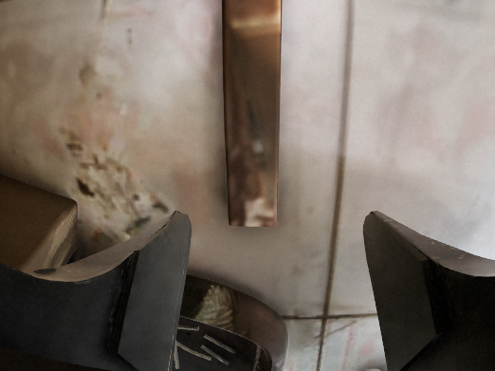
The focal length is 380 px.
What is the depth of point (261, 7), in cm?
20.9
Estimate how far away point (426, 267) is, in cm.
8.6
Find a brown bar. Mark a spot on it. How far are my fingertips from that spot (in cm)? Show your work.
Where the fingertips would meet: pixel (275, 210), depth ~ 14.2 cm
Brown bar: pixel (255, 89), depth ~ 22.9 cm
Ahead = object depth - fingertip depth = 22.9 - 14.2 = 8.7 cm
Right of the fingertips ~ -1.3 cm
Down from the fingertips ~ -6.1 cm
Straight-line distance = sqrt(ahead**2 + right**2 + down**2) = sqrt(8.7**2 + (-1.3)**2 + (-6.1)**2) = 10.7 cm
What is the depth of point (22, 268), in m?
0.20
